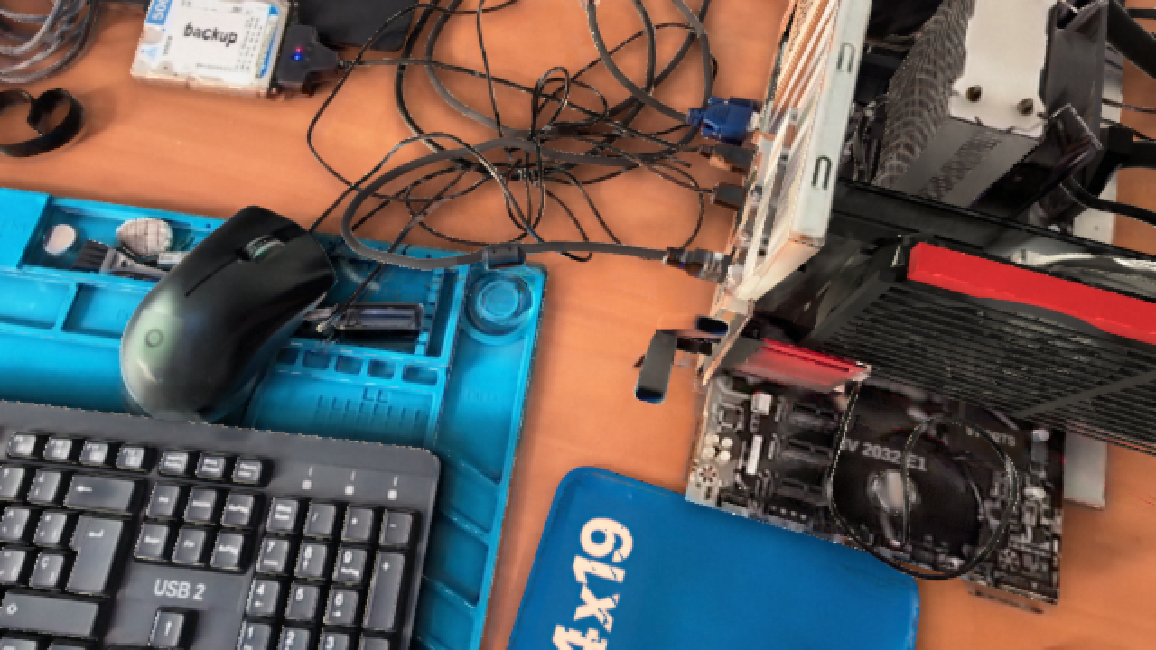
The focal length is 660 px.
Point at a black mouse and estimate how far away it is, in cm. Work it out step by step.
Pixel: (205, 322)
Endpoints: (148, 411), (293, 220)
Size in pixels = sqrt((293 - 148)^2 + (411 - 220)^2) = 240 px
Real size: about 12.4 cm
Distance = focal length * real size / size in pixels = 660 * 12.4 / 240 = 34.1 cm
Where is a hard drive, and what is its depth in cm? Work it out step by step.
Pixel: (270, 67)
Endpoints: (135, 50), (334, 50)
Size in pixels = 334 - 135 = 199 px
Real size: about 13.2 cm
Distance = focal length * real size / size in pixels = 660 * 13.2 / 199 = 43.8 cm
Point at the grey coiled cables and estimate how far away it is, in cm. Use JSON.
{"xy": [56, 17], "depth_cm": 42.4}
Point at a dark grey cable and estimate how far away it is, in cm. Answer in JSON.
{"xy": [501, 251], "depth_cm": 35.1}
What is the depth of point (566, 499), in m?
0.352
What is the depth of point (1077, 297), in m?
0.235
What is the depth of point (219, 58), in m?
0.432
